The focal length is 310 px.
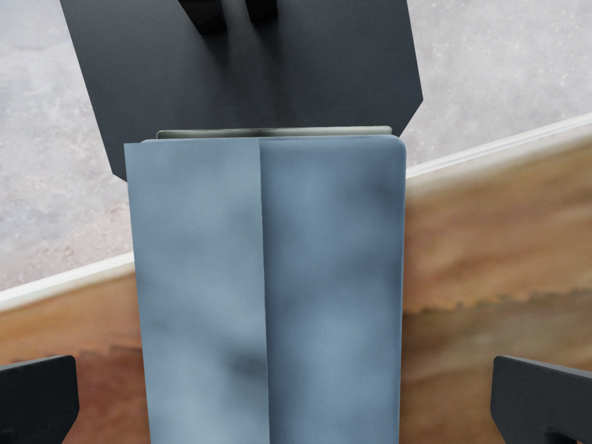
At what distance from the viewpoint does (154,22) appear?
56.3cm

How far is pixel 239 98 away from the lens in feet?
1.905

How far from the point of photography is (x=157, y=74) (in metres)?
0.575

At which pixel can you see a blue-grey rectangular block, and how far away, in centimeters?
(258, 303), 5.6 centimeters

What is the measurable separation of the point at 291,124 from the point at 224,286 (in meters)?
0.565

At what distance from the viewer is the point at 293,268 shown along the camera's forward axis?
59mm

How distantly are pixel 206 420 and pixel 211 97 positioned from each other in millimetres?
601

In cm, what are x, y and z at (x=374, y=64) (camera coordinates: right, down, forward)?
(14.5, -28.8, 57.3)

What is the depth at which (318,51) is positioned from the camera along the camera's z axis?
570 mm

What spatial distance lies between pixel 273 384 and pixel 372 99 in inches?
23.57

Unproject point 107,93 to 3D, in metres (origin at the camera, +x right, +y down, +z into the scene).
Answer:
(-0.348, -0.238, 0.579)

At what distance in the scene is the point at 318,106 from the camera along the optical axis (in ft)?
1.912

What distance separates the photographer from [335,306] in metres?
0.060

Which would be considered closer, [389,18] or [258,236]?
[258,236]

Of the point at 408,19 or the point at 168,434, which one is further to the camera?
the point at 408,19

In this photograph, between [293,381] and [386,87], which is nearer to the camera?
[293,381]

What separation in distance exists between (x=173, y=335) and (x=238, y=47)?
2.024ft

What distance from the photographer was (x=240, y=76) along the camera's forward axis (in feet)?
1.888
